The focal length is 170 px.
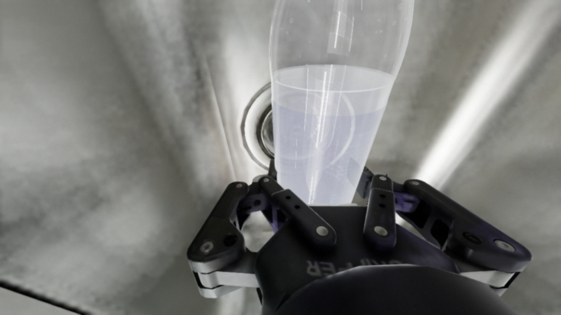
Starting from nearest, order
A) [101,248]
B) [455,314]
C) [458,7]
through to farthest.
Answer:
1. [455,314]
2. [101,248]
3. [458,7]

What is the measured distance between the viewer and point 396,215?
254 millimetres

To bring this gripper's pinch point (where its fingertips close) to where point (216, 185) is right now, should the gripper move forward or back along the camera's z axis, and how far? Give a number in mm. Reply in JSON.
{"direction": "forward", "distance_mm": 36}

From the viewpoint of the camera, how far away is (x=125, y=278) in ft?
0.324

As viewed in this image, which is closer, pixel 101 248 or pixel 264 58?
pixel 101 248

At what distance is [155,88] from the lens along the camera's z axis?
12.5cm

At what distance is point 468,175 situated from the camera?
0.171 meters

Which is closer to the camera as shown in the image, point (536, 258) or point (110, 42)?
point (110, 42)

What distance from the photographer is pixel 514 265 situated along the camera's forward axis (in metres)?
0.067

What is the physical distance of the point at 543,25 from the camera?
11.5cm

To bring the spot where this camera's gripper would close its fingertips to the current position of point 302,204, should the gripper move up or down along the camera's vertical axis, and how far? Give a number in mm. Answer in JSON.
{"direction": "down", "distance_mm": 19}

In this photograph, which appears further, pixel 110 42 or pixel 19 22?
pixel 110 42

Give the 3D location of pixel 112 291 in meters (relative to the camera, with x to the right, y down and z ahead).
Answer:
(-0.090, 0.071, 0.091)

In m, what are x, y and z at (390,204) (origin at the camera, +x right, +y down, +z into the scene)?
(0.057, 0.024, 0.088)

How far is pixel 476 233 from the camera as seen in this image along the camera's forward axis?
0.249 ft

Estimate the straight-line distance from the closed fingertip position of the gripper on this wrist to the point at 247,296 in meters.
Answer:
0.204

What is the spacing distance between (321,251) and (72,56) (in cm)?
14.0

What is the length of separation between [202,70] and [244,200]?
0.364 ft

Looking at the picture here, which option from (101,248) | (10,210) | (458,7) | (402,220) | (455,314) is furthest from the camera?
(402,220)

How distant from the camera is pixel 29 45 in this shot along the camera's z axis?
6.3 centimetres

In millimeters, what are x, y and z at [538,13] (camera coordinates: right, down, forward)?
(172, -96, 114)

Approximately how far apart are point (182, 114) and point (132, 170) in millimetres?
63

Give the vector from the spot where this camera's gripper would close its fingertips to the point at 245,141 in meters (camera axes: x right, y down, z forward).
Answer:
(-0.069, -0.023, 0.012)

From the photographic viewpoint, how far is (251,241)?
28.0 centimetres

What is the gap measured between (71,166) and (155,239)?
0.240 feet

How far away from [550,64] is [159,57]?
272mm
